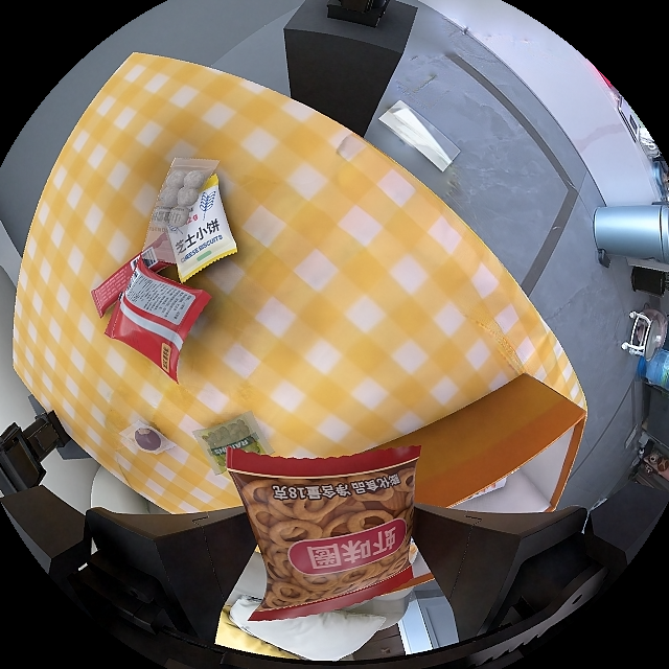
**Give me the direct distance from the shrimp ring snack bag at pixel 347,511 to the white rectangular strip at pixel 438,150.
(A) 56 in
(B) 30 in**
(B)

**Does the gap between the lens and the red snack packet at pixel 116,284 exceed 4.1 in?
(A) No
(B) Yes**
(B)

**Work out how far the spot at pixel 168,286 is from the red snack bag at pixel 146,304.
(A) 1 in
(B) 2 in**
(A)

**Which of these is closer to the viewer: the spot at pixel 339,571 or the red snack bag at pixel 146,304?
(A) the red snack bag at pixel 146,304
(B) the spot at pixel 339,571**
(B)

**Given the shrimp ring snack bag at pixel 347,511 and the white rectangular strip at pixel 438,150, return the one farther from the camera.
(A) the white rectangular strip
(B) the shrimp ring snack bag**
(A)

**Would you say the spot at pixel 168,286 sits under 4 in away from the camera?
(A) No
(B) Yes**
(A)

